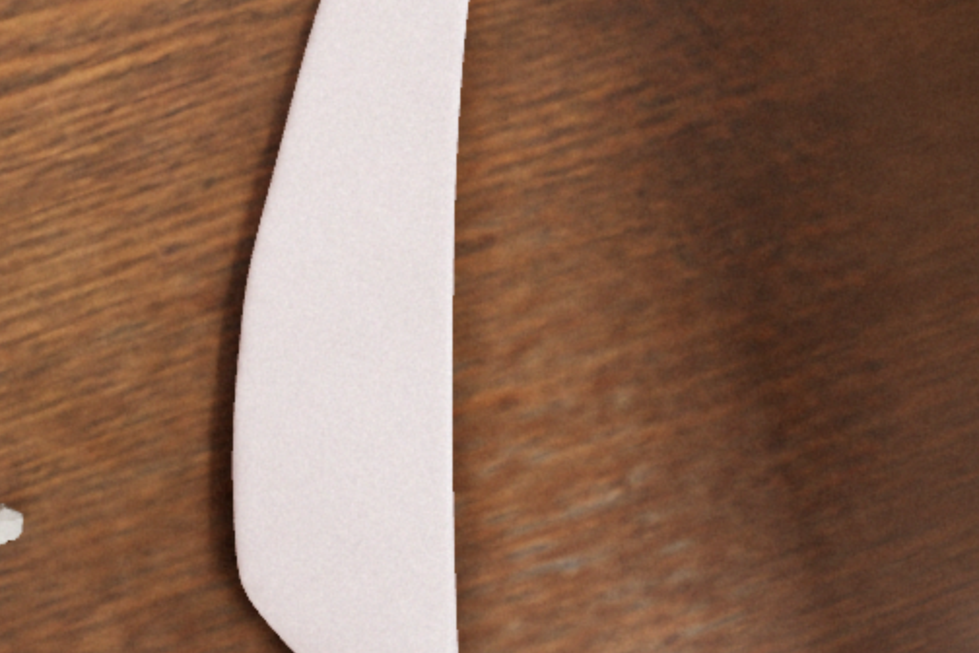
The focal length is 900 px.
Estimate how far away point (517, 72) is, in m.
0.093
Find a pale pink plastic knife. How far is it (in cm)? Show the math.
Position in the image: (348, 391)
Opposite edges: (237, 552), (454, 545)
Size in the image = √((454 - 237)² + (552 - 545)²) = 217 px
Physical size ≈ 2.2 cm
Depth = focal length · physical size / size in the image = 900 · 2.2 / 217 = 9.1 cm
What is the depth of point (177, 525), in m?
0.093
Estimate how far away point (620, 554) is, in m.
0.095
